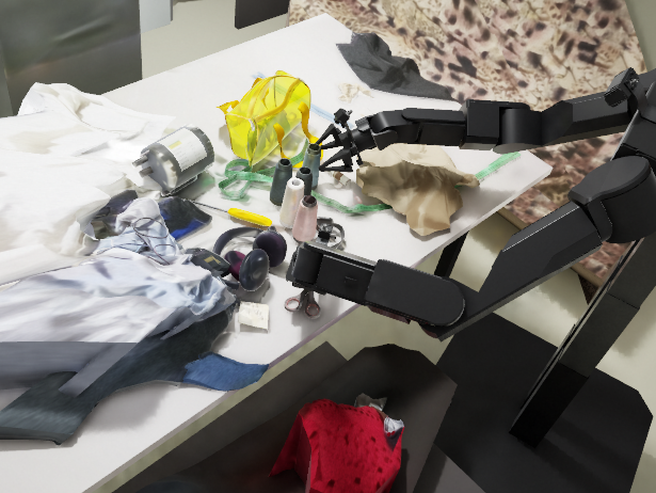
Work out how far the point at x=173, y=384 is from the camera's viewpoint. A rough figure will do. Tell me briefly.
Depth: 1.4 metres.
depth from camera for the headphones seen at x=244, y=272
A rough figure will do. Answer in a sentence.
Its depth is about 1.5 metres.
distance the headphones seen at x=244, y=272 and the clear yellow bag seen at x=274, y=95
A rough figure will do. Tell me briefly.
approx 0.6 metres
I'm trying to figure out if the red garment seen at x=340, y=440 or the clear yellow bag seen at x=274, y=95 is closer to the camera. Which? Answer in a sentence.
The red garment is nearer the lens.
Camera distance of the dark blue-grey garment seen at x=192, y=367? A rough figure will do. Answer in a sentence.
It's roughly 1.4 metres from the lens.
